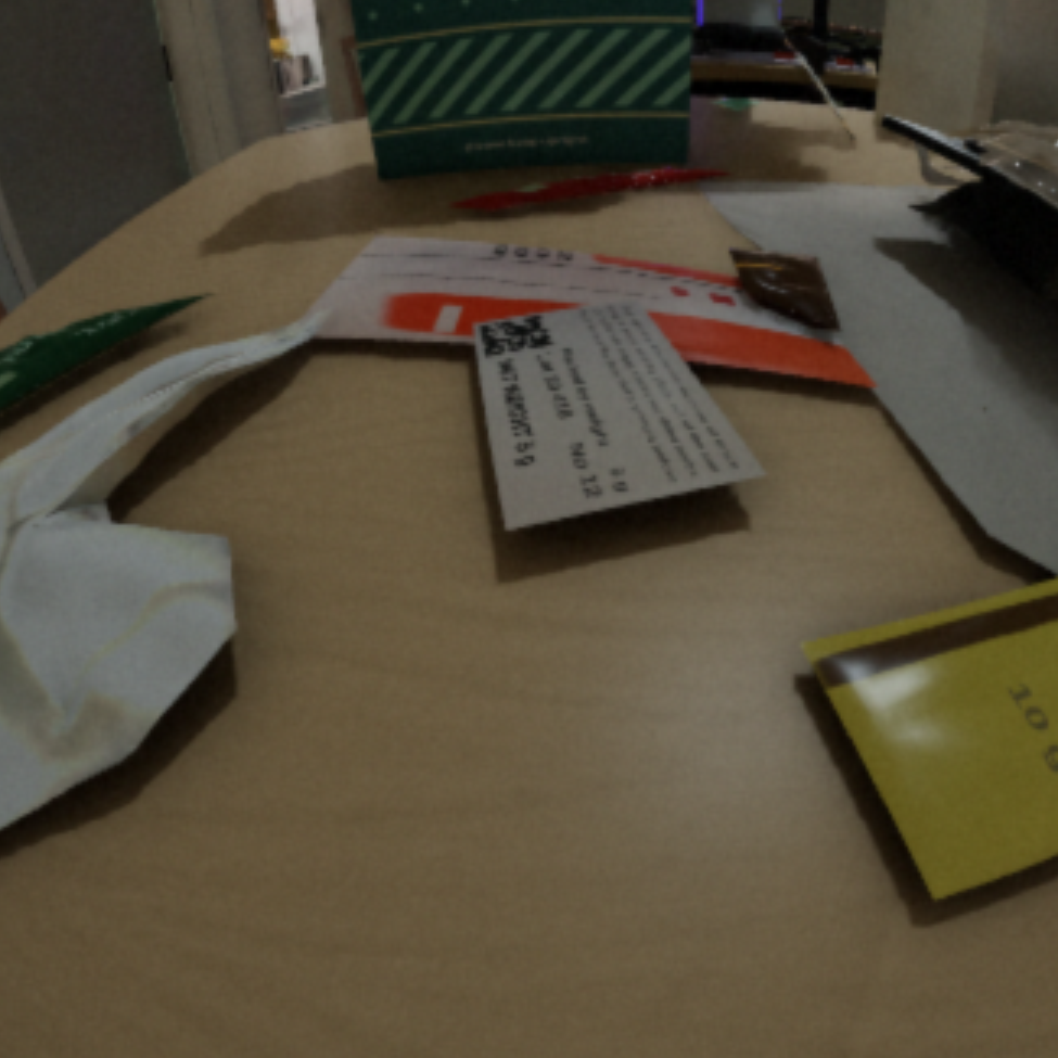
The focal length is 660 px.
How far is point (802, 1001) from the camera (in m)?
0.077
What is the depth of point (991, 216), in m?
0.253
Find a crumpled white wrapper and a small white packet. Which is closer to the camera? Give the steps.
Crumpled white wrapper: at (43, 646), depth ≈ 10.9 cm
Small white packet: at (633, 418), depth ≈ 16.0 cm
Depths: 10.9 < 16.0
Answer: crumpled white wrapper
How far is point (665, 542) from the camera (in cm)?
14.6
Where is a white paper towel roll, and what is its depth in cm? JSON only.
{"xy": [958, 8], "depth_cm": 40.7}
